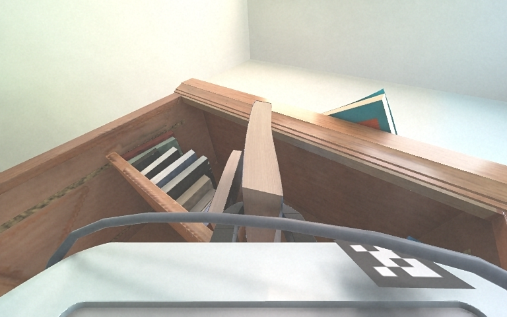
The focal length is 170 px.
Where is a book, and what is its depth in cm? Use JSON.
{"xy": [258, 164], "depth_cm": 15.1}
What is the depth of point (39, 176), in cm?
35.4
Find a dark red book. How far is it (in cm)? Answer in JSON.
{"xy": [168, 135], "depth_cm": 51.5}
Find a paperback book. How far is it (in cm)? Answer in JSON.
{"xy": [362, 109], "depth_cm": 33.4}
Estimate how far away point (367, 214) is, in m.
0.462
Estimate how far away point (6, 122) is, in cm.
86.8
